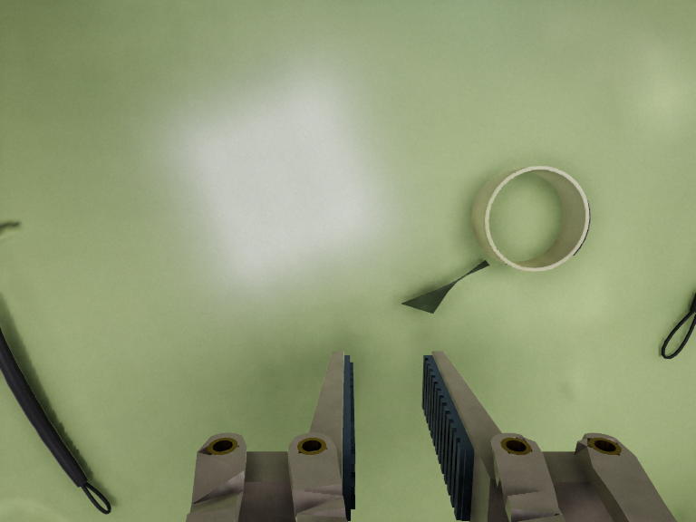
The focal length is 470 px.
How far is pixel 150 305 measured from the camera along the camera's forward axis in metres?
0.209

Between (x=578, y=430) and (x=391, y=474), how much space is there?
0.303ft

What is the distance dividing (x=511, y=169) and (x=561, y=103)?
3.4 centimetres

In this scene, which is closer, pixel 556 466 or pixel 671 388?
pixel 556 466

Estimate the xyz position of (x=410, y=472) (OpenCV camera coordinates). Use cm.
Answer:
(3.0, 10.2, 22.5)

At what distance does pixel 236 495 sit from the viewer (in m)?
0.083

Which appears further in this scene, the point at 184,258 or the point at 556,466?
the point at 184,258

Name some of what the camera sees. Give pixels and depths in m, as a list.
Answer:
- black looped cord [693, 305]: 0.213 m

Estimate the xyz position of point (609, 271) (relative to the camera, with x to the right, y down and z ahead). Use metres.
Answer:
(0.119, 0.005, 0.213)

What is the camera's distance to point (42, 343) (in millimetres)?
210

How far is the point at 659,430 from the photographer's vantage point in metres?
0.225

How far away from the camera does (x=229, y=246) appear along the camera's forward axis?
20.6cm

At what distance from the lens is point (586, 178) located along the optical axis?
0.678 feet

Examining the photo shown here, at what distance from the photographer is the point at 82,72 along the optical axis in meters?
0.194

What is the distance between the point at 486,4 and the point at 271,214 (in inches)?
4.96

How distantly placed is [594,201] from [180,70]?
188mm

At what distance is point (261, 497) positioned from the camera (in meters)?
0.093

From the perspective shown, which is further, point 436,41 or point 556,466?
point 436,41
